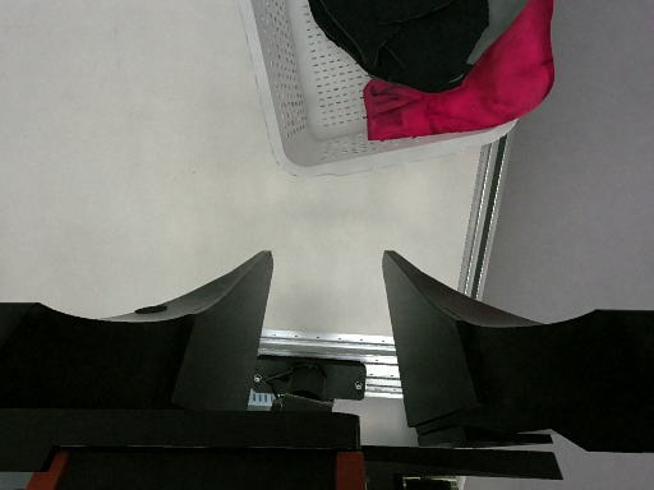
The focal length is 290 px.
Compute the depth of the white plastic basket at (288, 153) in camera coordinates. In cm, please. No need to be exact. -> ~32 cm
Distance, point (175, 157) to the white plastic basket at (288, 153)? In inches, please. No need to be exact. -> ~8 in
